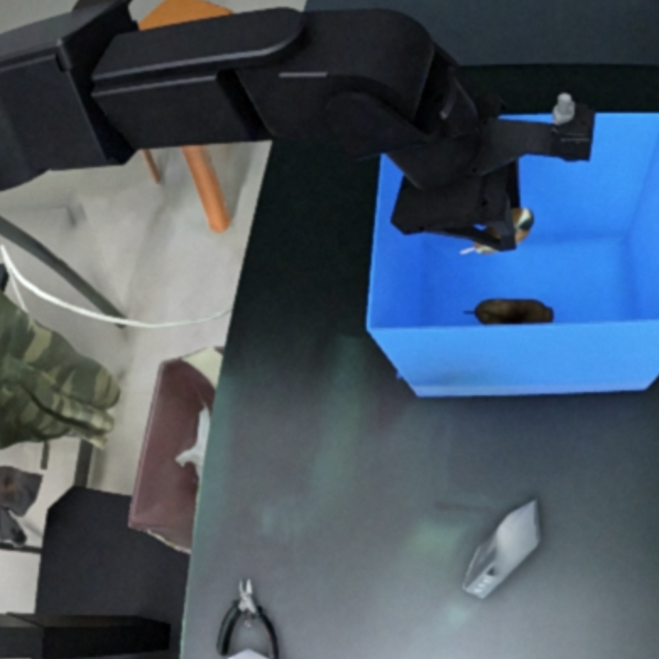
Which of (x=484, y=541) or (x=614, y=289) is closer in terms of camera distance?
(x=484, y=541)

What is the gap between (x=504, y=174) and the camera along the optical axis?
0.383m

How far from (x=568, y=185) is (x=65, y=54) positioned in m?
0.452

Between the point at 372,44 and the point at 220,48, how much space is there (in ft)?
0.295

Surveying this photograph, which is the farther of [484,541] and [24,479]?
[24,479]

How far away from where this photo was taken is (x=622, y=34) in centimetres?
72.0

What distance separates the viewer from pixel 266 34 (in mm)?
322

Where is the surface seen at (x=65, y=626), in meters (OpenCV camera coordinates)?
(-0.396, 0.425, 0.774)

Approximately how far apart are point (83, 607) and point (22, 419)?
0.388 m

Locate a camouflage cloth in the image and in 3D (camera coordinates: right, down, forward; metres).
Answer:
(34,374), at (-0.562, 0.090, 1.084)

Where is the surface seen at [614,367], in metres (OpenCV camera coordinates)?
(0.238, 0.035, 0.479)

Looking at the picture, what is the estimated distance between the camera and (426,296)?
25.18 inches

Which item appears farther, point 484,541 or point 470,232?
point 484,541

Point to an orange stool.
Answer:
(215, 200)

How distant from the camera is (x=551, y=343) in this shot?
0.434 metres

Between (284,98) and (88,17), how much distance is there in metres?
0.165

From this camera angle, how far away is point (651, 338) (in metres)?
0.410

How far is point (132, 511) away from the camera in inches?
28.77

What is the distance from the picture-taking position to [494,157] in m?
0.356
